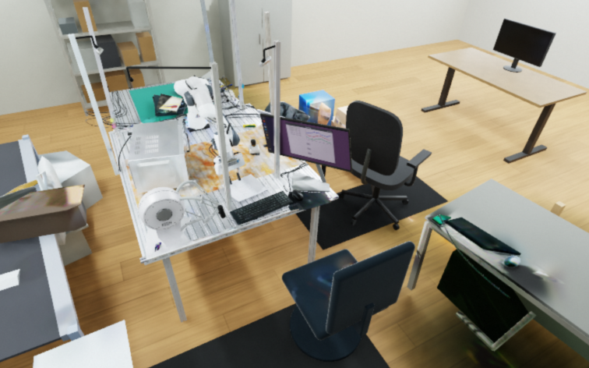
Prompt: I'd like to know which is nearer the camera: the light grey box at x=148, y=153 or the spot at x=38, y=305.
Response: The spot at x=38, y=305.

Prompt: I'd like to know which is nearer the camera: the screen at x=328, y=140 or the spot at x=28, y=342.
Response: The spot at x=28, y=342.

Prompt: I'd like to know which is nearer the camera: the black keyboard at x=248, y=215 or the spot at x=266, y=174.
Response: The black keyboard at x=248, y=215.

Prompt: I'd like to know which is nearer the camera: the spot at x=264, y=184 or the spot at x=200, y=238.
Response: The spot at x=200, y=238.

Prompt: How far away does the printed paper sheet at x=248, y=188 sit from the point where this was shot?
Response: About 2.39 meters.

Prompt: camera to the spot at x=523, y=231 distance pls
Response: About 2.15 meters.

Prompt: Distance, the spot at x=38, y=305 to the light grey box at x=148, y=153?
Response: About 0.94 meters.

